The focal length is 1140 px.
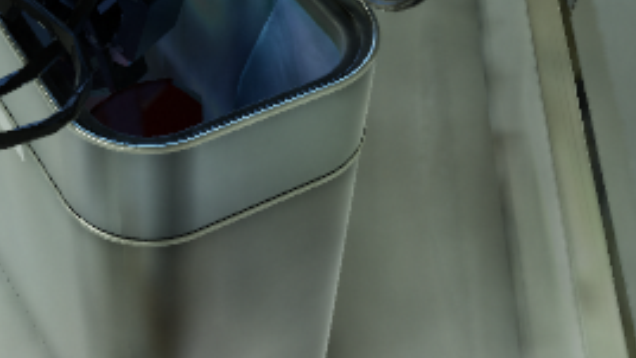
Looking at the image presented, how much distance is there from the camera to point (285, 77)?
0.450 meters

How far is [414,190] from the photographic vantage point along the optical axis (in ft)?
2.096

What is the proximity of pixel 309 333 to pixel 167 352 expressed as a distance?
77mm

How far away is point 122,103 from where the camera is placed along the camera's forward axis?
1.672 ft

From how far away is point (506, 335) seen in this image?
58.0 cm

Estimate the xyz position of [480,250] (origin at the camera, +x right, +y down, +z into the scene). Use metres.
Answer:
(0.088, 0.039, 0.615)

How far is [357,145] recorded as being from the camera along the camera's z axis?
423mm

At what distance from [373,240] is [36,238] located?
0.207 meters

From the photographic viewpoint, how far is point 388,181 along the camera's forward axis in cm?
64.2

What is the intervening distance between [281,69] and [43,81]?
0.108 metres

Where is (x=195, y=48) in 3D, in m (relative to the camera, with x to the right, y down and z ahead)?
(-0.057, -0.061, 0.530)

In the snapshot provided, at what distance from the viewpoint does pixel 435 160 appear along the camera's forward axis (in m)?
0.656

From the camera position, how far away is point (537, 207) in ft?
1.830

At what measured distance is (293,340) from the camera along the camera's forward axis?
49.2 cm

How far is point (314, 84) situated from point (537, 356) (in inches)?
8.50

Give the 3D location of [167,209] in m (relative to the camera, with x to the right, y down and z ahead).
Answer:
(-0.050, 0.010, 0.378)
